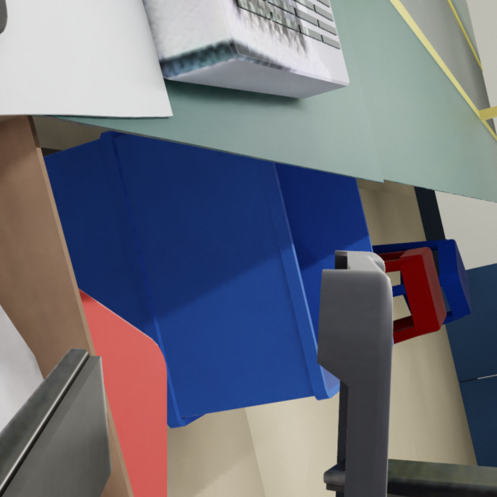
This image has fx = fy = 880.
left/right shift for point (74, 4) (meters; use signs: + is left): 0.122
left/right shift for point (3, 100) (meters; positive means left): 0.128
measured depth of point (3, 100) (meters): 0.344
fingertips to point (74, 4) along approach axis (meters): 0.289
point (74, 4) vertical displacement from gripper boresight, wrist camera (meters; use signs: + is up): 0.063
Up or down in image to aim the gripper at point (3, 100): up
